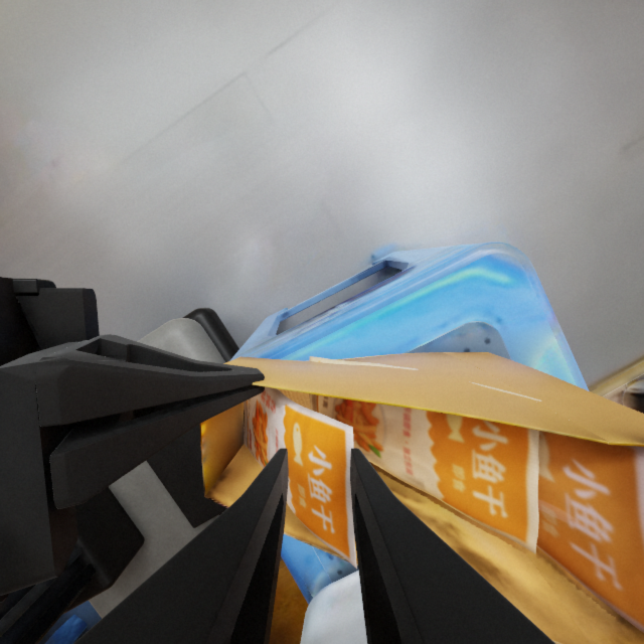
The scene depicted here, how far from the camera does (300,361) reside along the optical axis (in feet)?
0.661

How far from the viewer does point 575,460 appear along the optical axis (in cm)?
10.5

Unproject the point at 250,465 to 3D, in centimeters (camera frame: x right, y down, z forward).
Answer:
(-4.7, 9.4, 18.5)

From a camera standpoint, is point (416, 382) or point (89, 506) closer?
point (416, 382)

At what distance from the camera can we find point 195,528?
0.505 m

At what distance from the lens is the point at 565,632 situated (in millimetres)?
95

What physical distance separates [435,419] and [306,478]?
6.8 cm

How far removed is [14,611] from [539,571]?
56.0 cm

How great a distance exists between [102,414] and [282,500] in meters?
0.066

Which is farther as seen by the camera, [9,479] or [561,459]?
[561,459]

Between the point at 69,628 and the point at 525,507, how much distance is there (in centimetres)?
120.5

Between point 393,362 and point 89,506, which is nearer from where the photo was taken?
point 393,362

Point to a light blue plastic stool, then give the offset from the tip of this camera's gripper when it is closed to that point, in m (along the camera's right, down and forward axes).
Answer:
(442,286), offset (0.085, -0.079, 0.089)

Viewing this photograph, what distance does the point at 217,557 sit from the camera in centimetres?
5.3

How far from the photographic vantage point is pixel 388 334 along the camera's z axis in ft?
0.665

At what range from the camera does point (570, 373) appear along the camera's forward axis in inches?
7.91

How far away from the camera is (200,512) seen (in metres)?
0.493

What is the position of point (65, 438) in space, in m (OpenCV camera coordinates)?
(-0.087, 0.039, 0.096)
